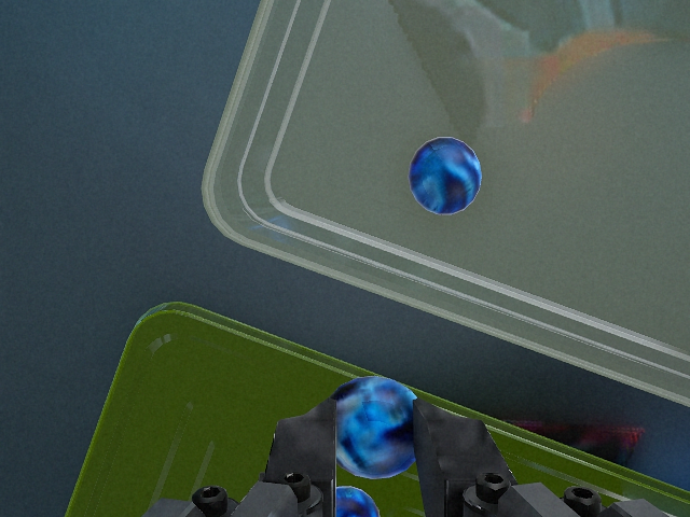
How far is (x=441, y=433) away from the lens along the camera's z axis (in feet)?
0.387

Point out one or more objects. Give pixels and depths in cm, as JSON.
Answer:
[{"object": "blue ball", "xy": [430, 171], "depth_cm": 20.8}]

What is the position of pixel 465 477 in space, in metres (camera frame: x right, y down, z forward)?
(0.021, 0.038, 0.100)

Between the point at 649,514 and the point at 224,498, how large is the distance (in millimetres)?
59

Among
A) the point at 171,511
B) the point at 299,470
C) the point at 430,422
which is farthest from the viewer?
the point at 430,422

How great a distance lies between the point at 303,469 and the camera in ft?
0.338

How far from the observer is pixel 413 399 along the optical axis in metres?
0.151

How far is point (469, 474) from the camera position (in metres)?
0.101

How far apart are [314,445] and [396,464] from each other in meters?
0.043

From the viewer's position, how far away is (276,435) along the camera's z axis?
117 mm

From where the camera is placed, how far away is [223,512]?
0.087m

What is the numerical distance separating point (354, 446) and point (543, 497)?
0.239 ft

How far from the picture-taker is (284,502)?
0.079m

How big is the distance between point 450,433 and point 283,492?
1.92 inches

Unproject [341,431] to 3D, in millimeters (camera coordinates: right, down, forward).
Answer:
(-1, 44, 146)

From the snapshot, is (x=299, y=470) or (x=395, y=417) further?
(x=395, y=417)

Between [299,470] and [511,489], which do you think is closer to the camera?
[511,489]

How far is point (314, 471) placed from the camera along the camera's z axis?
102 mm
